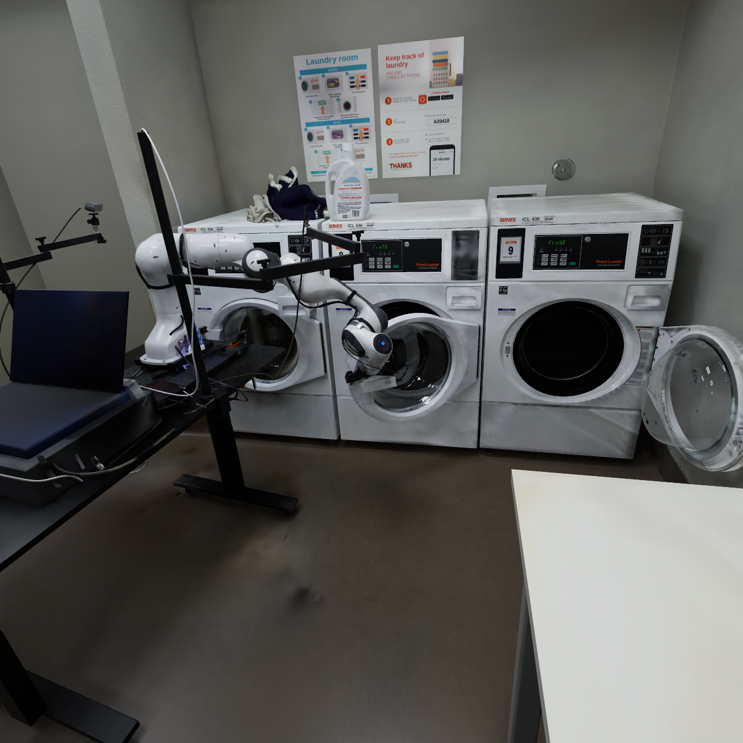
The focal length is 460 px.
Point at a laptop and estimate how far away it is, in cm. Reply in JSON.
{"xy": [84, 342], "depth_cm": 122.4}
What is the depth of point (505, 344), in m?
2.009
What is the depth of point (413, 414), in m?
1.976
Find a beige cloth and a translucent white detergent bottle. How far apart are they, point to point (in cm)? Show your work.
Beige cloth: pixel (267, 215), depth ~ 210.8 cm
Translucent white detergent bottle: pixel (351, 186), depth ~ 189.9 cm
Gap in the image plane ~ 39.6 cm
Depth gap = 210.8 - 189.9 = 20.9 cm
Straight-line distance = sqrt(gap in the image plane**2 + depth gap**2) = sqrt(39.6**2 + 20.9**2) = 44.8 cm
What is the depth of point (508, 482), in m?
2.099
